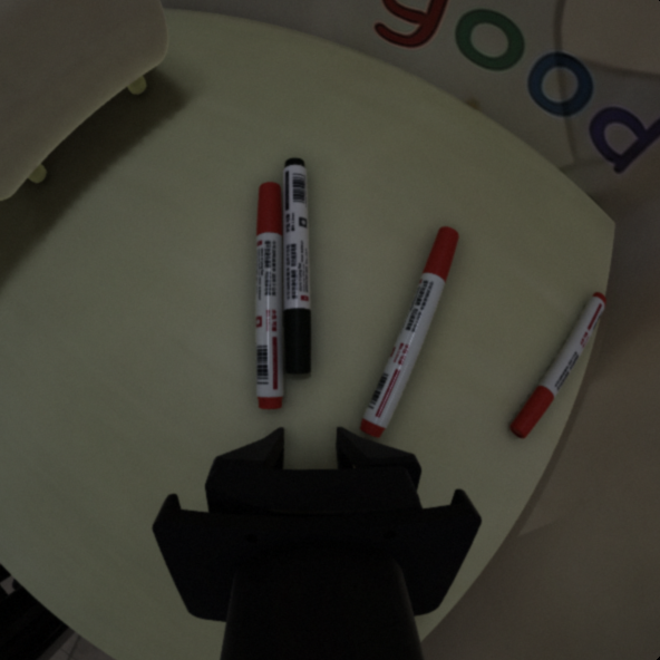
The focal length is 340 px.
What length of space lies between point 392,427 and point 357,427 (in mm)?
22

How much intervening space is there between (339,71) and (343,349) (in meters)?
0.236

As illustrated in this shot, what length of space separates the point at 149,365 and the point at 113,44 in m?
0.215

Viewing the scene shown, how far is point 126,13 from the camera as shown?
0.110 m

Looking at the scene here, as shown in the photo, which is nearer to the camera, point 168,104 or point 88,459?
point 88,459

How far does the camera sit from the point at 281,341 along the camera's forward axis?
0.616 feet

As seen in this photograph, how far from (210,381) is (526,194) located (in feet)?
0.916

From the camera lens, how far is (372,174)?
0.218 metres

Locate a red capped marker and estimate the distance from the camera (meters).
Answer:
[392, 378], 0.187 meters

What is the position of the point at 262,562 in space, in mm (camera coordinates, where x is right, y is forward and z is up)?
(-18, 78, -66)

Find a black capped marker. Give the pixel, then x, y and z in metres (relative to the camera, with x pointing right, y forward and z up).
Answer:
(299, 271), at (-0.017, 0.189, 0.033)

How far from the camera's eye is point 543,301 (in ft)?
0.720

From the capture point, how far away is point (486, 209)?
224mm

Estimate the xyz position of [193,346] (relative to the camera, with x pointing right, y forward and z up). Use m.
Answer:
(-0.083, 0.194, -0.010)

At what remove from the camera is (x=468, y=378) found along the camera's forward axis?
207 millimetres

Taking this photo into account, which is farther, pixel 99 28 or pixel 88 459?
pixel 88 459

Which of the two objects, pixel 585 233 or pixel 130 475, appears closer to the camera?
pixel 130 475

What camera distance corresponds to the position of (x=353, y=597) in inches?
2.53

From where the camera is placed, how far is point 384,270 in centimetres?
21.0
